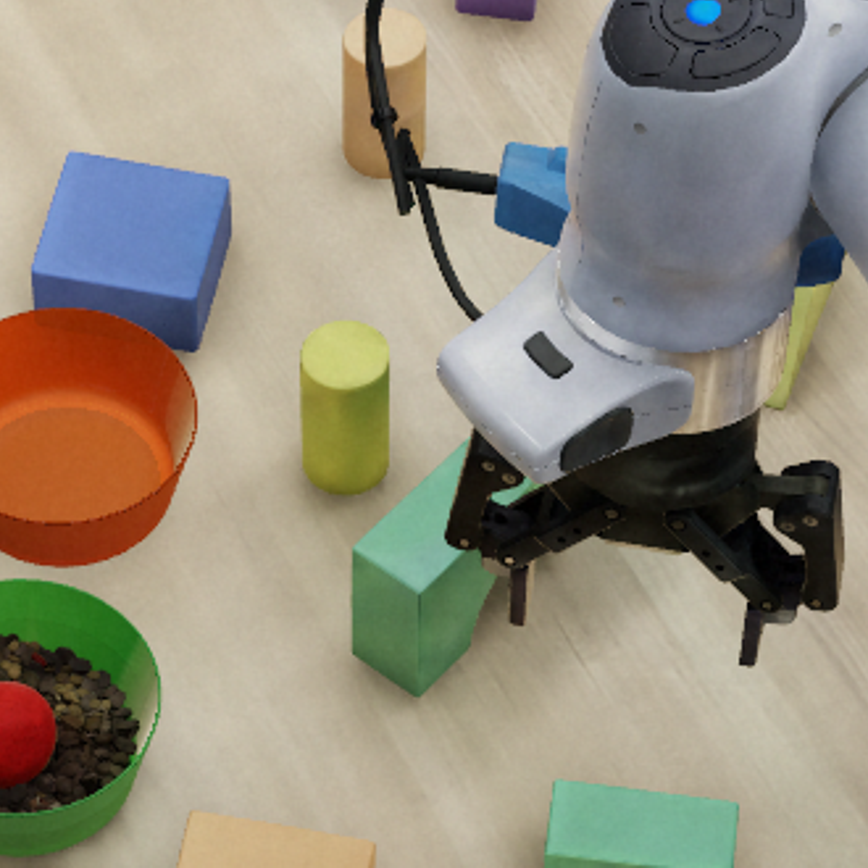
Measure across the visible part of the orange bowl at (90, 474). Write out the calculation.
Real size ≈ 11.9 cm
Edges: (5, 318), (132, 546)
Size in pixels = √((132 − 5)² + (546 − 318)²) = 261 px
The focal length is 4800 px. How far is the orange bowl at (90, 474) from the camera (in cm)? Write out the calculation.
Distance from the camera = focal length × real size ÷ size in pixels = 4800 × 11.9 ÷ 261 = 218.9 cm
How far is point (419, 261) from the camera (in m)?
2.19
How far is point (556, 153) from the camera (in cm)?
186.1
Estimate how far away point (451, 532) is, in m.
1.88
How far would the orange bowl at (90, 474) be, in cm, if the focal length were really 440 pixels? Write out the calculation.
Distance from the camera = focal length × real size ÷ size in pixels = 440 × 11.9 ÷ 261 = 20.1 cm
